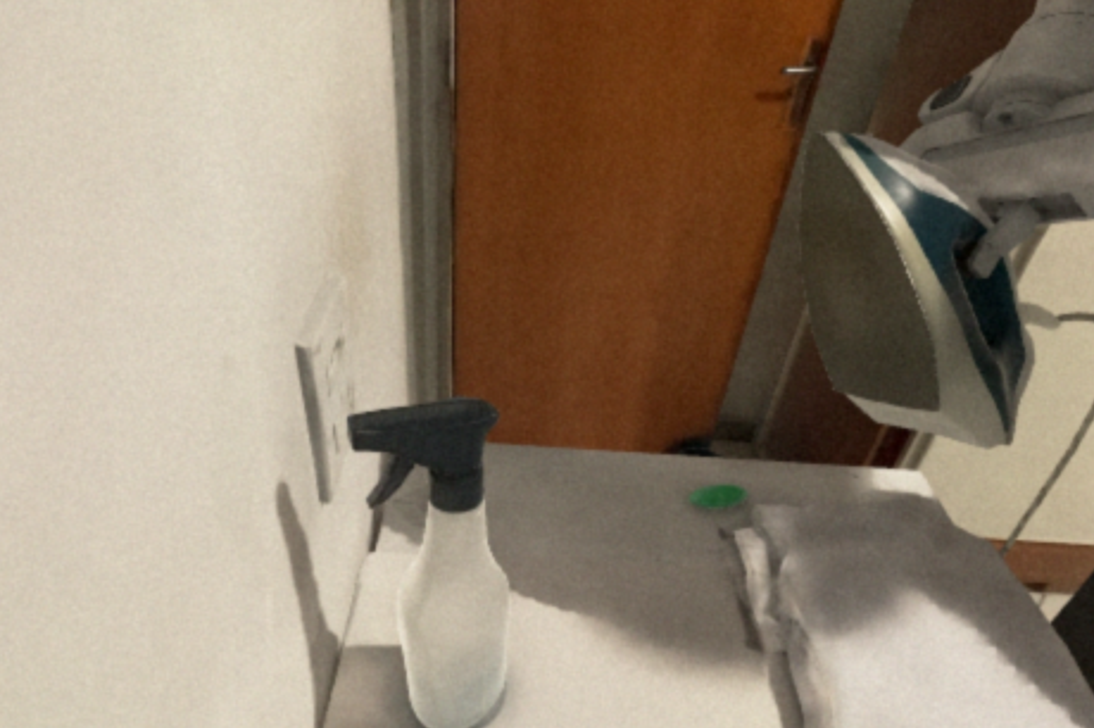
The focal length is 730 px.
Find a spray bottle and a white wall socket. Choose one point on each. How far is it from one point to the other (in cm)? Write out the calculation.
Spray bottle: at (448, 672), depth ≈ 44.7 cm
White wall socket: at (329, 355), depth ≈ 41.7 cm
Gap across the image ≈ 20.0 cm
Depth gap = 44.7 − 41.7 = 3.0 cm
Distance = √(gap across the image² + depth gap²) = √(20.0² + 3.0²) = 20.2 cm
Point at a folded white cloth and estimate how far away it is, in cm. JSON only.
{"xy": [904, 607], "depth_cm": 56.6}
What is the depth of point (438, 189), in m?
1.401
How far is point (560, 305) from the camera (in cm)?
163.2
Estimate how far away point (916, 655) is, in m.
0.535
